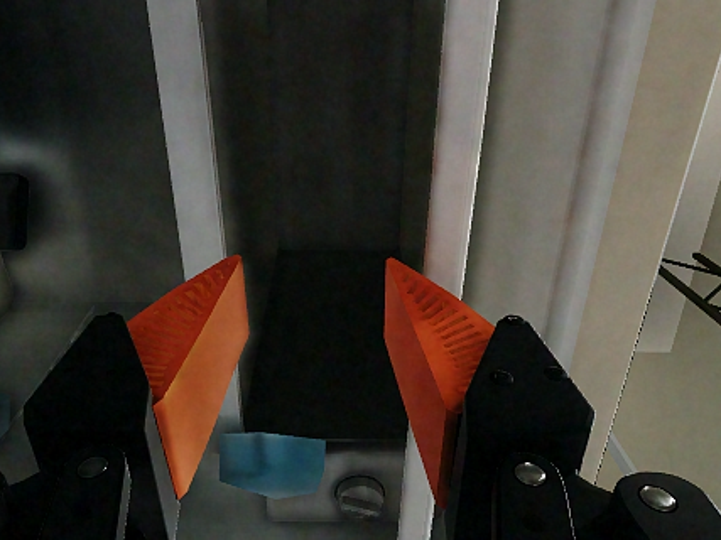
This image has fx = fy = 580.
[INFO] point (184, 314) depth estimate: 0.128 m
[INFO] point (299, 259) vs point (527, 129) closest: point (527, 129)
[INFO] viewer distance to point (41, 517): 0.085 m
